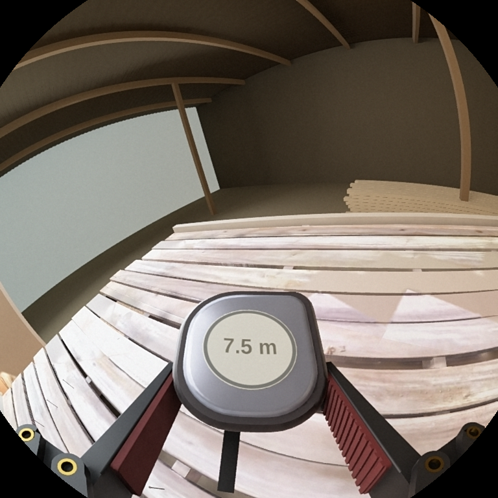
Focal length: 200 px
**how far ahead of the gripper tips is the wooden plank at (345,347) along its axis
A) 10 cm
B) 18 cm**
B)

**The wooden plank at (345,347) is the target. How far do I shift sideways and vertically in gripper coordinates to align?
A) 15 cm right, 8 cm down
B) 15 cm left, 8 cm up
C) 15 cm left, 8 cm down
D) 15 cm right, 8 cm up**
A)

